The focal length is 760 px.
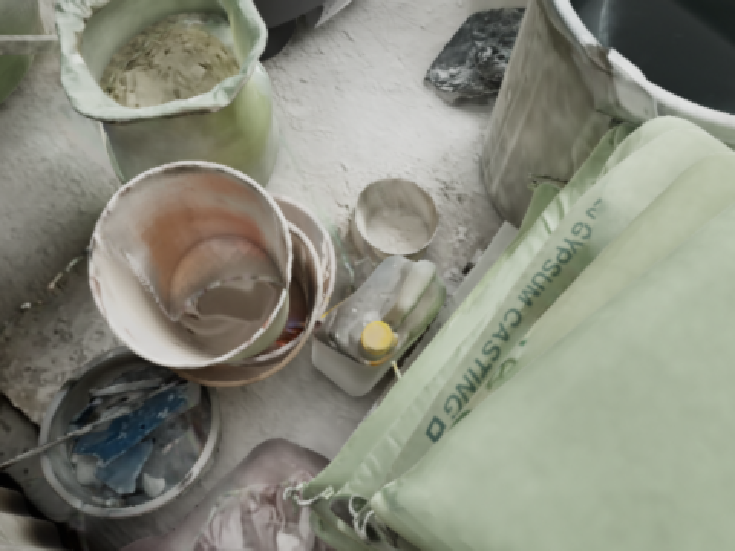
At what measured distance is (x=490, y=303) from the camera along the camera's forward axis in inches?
36.82

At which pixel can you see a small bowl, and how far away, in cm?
(398, 215), 146.7 cm

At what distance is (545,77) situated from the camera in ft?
3.561

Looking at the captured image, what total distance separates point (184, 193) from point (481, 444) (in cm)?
57.4

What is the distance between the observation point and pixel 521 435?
636 mm

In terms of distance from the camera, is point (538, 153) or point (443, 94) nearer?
point (538, 153)

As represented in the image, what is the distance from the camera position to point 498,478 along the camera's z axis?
630 mm

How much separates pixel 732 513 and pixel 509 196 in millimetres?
857

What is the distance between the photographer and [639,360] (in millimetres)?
646

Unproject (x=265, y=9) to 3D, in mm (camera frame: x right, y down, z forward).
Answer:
(-179, -467, 1330)

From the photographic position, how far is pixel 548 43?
1042 mm

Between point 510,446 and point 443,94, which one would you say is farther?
point 443,94

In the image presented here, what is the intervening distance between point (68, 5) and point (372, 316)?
60.8cm

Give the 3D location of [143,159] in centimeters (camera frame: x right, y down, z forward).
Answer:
(-33.0, -17.0, 111.6)

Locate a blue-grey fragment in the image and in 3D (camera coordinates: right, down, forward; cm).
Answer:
(123,478), at (-37.1, 30.9, 115.3)

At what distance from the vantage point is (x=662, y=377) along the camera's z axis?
644mm

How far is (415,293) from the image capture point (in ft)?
3.590

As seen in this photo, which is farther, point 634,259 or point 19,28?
point 19,28

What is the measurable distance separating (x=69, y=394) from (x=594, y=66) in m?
0.896

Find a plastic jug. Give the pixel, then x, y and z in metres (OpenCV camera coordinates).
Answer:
(391, 285), at (0.036, 0.015, 1.152)
